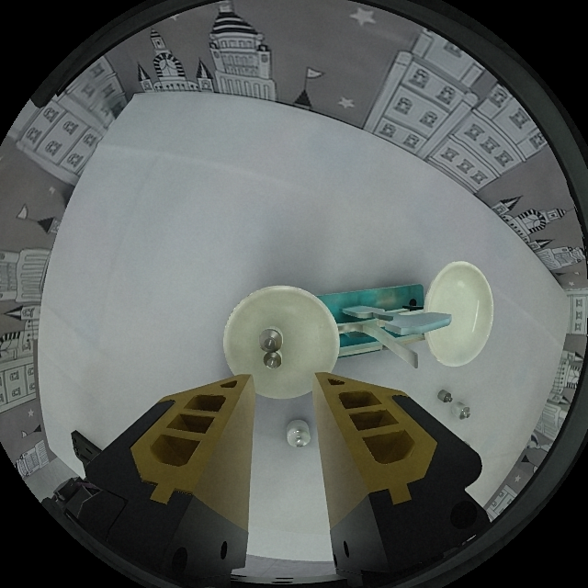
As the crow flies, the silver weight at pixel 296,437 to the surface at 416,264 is 22.1 centimeters.
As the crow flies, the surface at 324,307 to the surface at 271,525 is 35.4 centimeters.
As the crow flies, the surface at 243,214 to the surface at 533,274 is 47.1 centimeters.
